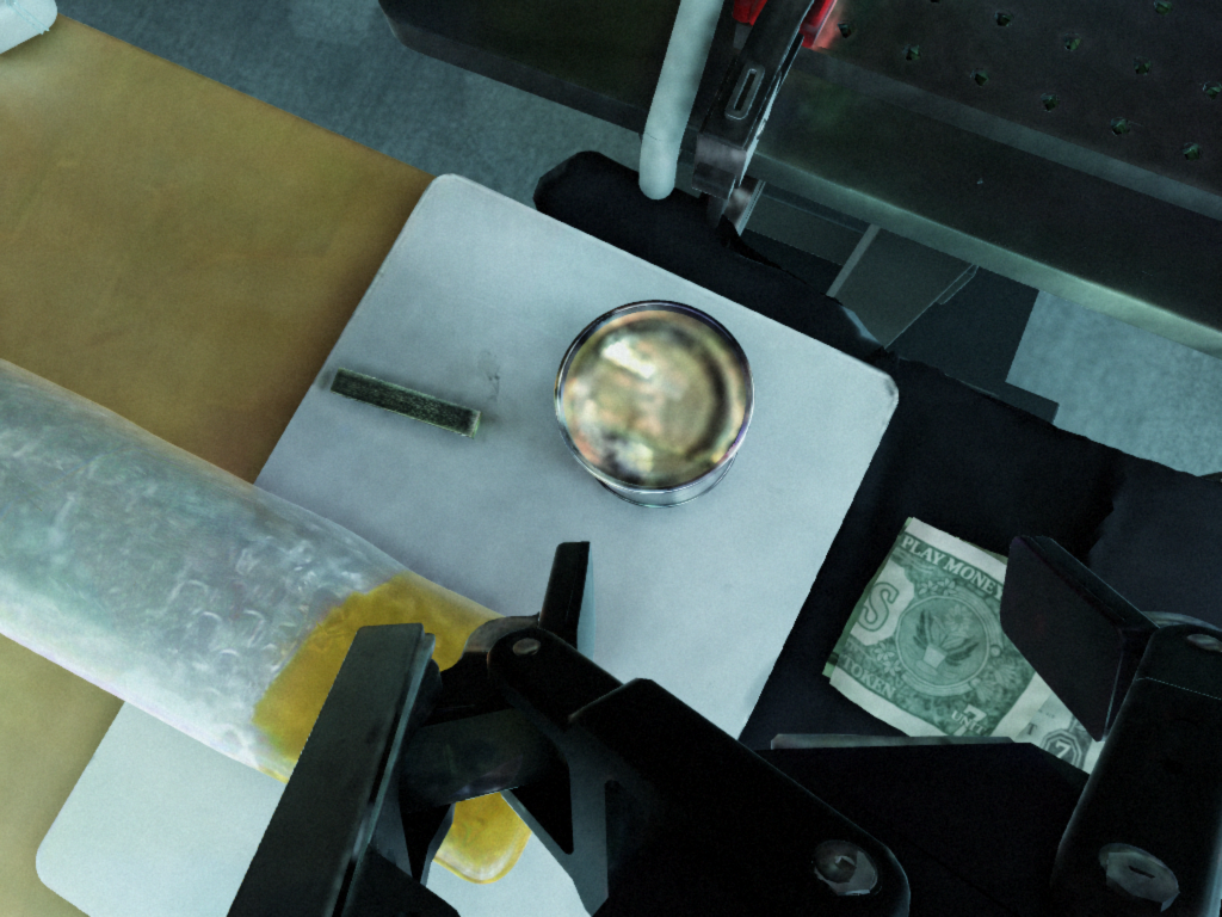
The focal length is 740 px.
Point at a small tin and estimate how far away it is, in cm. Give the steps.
Pixel: (655, 410)
Endpoints: (584, 327), (728, 471)
Apparent size = √((728 - 584)² + (471 - 327)²) = 204 px
True size ≈ 6.6 cm
Depth = focal length × true size / apparent size = 740 × 6.6 / 204 = 23.9 cm
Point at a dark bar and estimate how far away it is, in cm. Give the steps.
Pixel: (442, 408)
Endpoints: (334, 379), (478, 425)
Apparent size = √((478 - 334)² + (425 - 379)²) = 151 px
True size ≈ 5.8 cm
Depth = focal length × true size / apparent size = 740 × 5.8 / 151 = 28.4 cm
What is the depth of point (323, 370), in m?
0.284
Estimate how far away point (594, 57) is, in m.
0.283
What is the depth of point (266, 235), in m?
0.316
